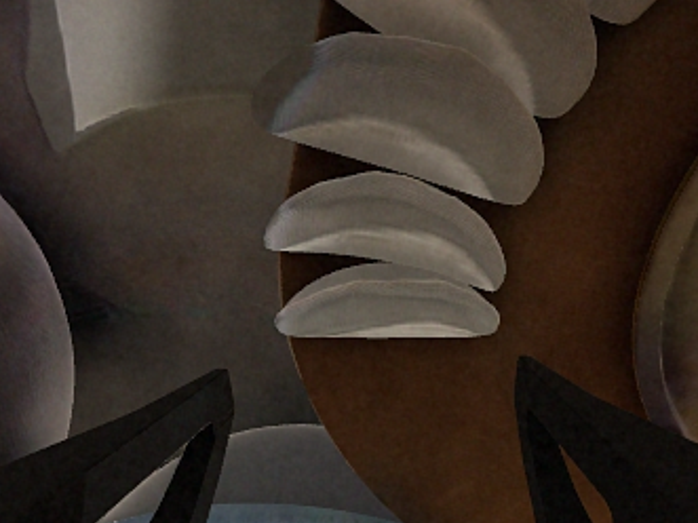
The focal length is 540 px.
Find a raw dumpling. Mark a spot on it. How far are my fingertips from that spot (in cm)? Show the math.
Where the fingertips would meet: pixel (373, 383), depth ≈ 14.1 cm
Raw dumpling: pixel (325, 306), depth ≈ 14.8 cm
Ahead = object depth - fingertip depth = 14.8 - 14.1 = 0.7 cm
Right of the fingertips ≈ -1.4 cm
Down from the fingertips ≈ -1.9 cm
Total distance = √(ahead² + right² + down²) = √(0.7² + (-1.4)² + (-1.9)²) = 2.5 cm
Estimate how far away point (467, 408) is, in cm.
18.5
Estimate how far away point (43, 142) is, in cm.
27.7
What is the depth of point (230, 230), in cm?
30.0
